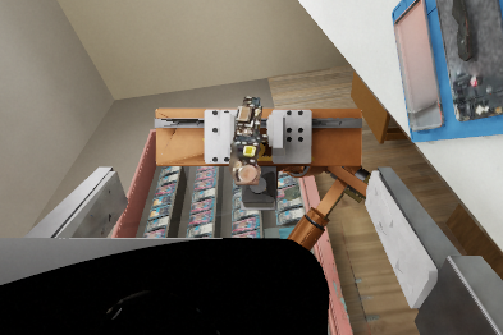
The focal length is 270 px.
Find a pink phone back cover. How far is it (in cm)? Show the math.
Location: (414, 40)
Endpoints: (408, 7), (428, 128)
Size in the image = √((428 - 408)² + (128 - 7)²) = 123 px
Physical size ≈ 16.2 cm
Distance from the camera = focal length · physical size / size in the image = 270 · 16.2 / 123 = 35.6 cm
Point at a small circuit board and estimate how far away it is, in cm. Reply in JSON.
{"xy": [251, 108], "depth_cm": 13.2}
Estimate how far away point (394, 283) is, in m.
1.124
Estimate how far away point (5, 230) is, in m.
1.417
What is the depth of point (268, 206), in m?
0.201
